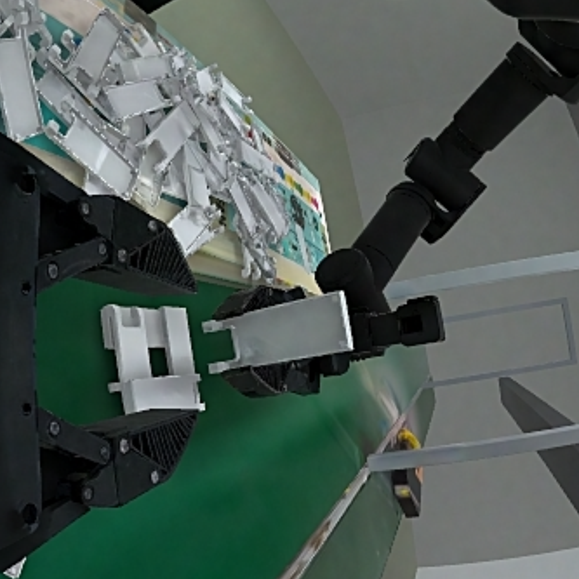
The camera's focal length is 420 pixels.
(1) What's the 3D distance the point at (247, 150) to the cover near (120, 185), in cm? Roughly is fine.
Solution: 28 centimeters.
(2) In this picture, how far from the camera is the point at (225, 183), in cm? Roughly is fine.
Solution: 52 centimeters.
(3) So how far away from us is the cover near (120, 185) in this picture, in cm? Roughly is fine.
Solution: 36 centimeters.
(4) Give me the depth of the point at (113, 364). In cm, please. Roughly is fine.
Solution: 35 centimeters.
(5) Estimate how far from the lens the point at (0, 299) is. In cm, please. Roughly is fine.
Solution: 7 centimeters.
